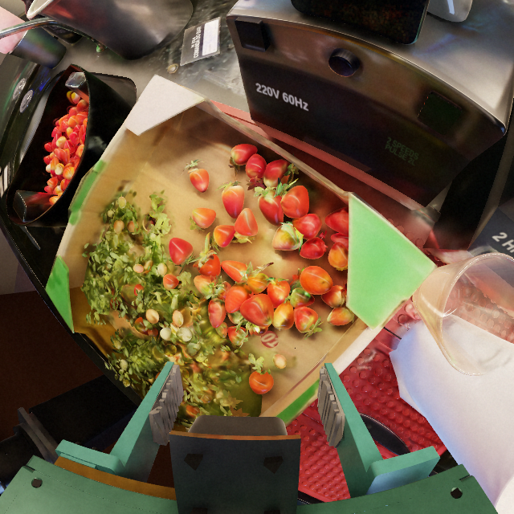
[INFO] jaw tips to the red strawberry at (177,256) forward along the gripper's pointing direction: 14.2 centimeters.
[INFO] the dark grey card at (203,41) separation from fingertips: 43.4 centimeters.
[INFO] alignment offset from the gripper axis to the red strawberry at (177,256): 7.8 centimeters left; 4.5 centimeters up.
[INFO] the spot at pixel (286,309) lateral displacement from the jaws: 3.3 centimeters right.
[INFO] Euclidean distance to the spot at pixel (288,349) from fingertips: 13.5 centimeters.
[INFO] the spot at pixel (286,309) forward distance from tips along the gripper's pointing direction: 11.3 centimeters.
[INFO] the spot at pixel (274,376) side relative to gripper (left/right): Right.
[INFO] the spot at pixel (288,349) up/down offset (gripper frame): 5.1 centimeters down.
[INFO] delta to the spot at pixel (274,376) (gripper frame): 2.4 centimeters right; 8.5 centimeters down; 11.7 centimeters forward.
